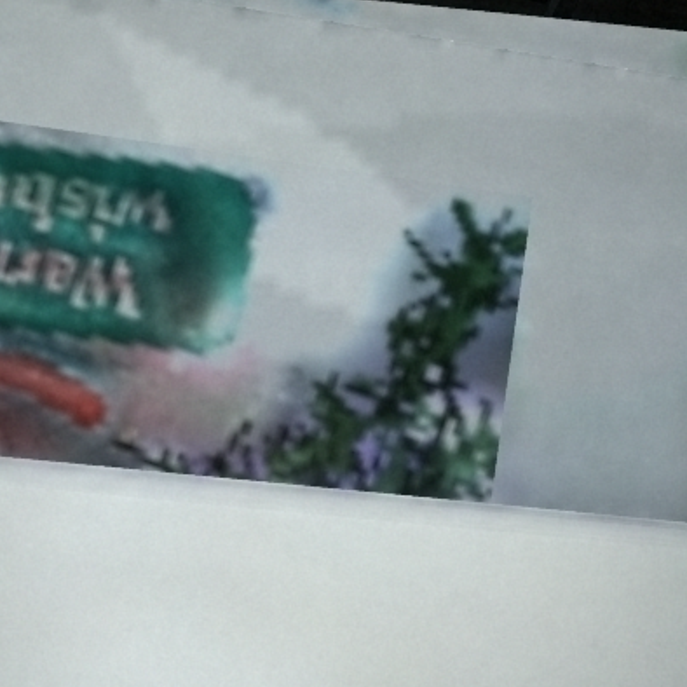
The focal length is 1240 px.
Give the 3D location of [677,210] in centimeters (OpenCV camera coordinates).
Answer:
(5.6, -2.2, 21.1)

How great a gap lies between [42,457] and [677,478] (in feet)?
0.350

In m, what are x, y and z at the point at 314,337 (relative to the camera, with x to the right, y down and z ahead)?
(-0.005, -0.001, 0.207)

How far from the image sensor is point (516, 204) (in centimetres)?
20.9

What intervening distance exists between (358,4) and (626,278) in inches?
2.53

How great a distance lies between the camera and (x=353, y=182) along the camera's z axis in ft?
0.681

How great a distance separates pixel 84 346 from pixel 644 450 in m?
0.096

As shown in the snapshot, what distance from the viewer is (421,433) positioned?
20.7 cm

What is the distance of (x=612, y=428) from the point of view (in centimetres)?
20.9

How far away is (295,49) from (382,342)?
2.00 inches

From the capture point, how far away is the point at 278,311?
207 millimetres

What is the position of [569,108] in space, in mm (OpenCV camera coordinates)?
(38, -39, 210)

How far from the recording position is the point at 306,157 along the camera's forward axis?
0.681ft

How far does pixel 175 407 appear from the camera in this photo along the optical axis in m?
0.205

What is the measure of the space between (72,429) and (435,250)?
0.222 feet

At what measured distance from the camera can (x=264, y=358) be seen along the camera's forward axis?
20.6cm

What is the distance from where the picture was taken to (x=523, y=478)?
208mm
